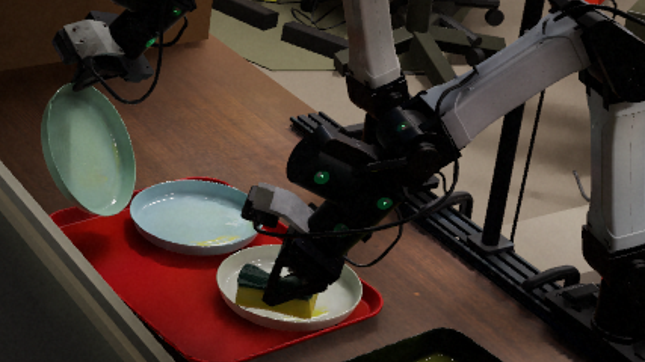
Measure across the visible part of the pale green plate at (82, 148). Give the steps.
Actual size: about 18.5 cm
Edge pixels: (62, 86), (113, 215)
Size in pixels = sqrt((113 - 62)^2 + (215 - 86)^2) = 139 px
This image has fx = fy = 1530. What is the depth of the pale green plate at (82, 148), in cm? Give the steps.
Distance from the camera = focal length * actual size / size in pixels = 1530 * 18.5 / 139 = 203.6 cm
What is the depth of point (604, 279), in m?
1.791
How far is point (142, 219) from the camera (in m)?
2.104
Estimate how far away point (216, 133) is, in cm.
237.7
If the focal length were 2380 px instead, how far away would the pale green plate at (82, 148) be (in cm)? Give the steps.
Distance from the camera = focal length * actual size / size in pixels = 2380 * 18.5 / 139 = 316.8 cm
